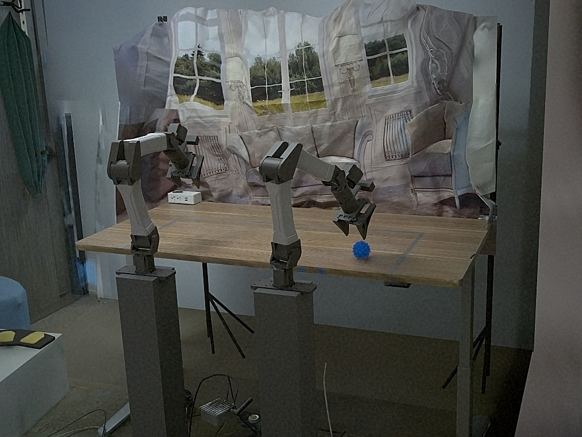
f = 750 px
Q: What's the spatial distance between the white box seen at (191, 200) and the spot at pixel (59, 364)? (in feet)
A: Close to 3.2 feet.
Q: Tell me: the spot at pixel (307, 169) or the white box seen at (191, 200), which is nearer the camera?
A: The spot at pixel (307, 169), by the look of it.
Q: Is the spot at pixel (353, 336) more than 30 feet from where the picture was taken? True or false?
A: false
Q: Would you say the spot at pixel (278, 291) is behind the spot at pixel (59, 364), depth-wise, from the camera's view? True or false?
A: false
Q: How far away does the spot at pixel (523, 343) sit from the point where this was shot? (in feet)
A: Estimated at 12.5 feet.
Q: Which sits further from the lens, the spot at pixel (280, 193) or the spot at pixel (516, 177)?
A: The spot at pixel (516, 177), I'd say.
